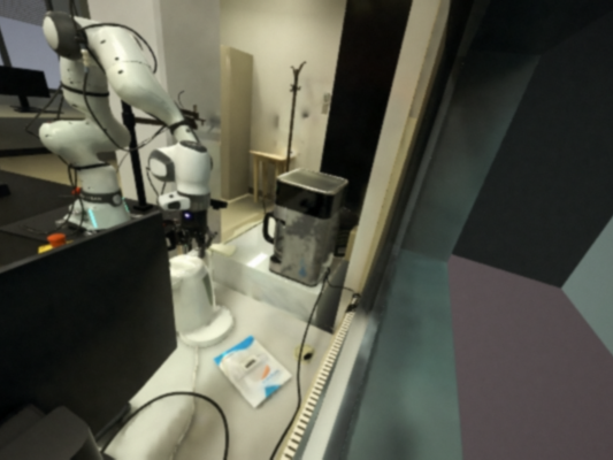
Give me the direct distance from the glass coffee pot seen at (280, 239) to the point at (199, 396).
0.496 m

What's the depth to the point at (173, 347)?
0.583 m

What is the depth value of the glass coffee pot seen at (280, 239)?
0.926 m

